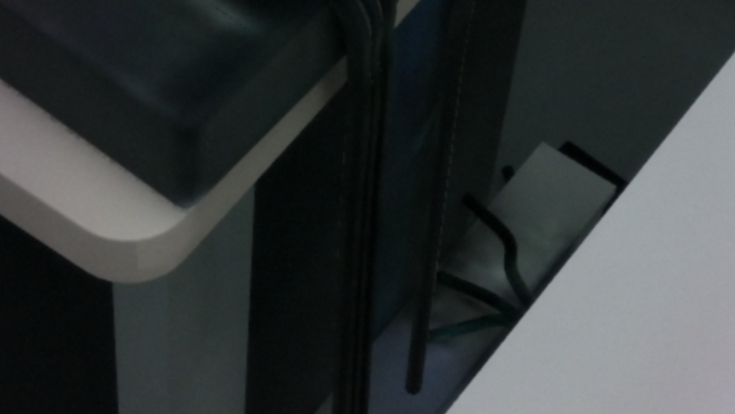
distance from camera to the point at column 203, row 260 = 1.02 metres
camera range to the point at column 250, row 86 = 0.69 metres
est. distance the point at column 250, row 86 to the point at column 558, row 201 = 0.88 metres
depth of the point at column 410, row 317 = 1.51 metres
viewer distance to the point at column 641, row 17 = 1.69 metres
